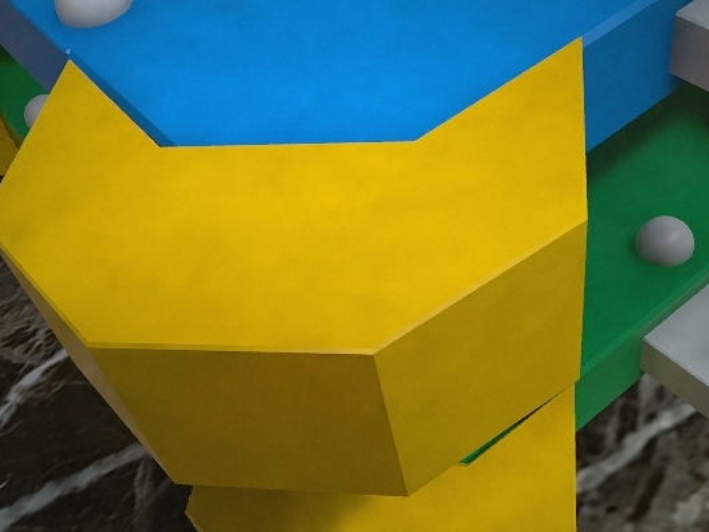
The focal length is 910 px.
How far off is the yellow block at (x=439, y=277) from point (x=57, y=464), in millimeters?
About 164 mm.

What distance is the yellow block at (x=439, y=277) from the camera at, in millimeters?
About 67 mm.

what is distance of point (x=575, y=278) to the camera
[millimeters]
About 74 mm.

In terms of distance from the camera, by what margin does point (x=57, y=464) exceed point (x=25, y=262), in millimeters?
About 131 mm.

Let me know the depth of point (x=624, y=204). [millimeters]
About 153 mm.

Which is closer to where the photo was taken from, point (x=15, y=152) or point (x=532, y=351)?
Point (x=532, y=351).

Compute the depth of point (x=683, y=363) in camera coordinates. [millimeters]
About 135 mm.

